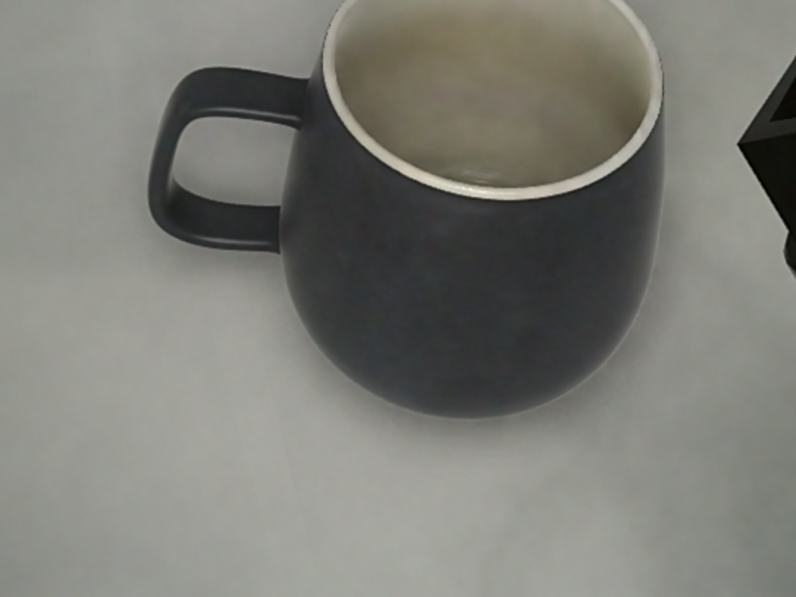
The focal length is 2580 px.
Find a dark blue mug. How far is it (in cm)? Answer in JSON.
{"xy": [428, 94], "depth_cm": 65.5}
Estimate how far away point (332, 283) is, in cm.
59.9
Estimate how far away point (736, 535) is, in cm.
61.9
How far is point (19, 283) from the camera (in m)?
0.647
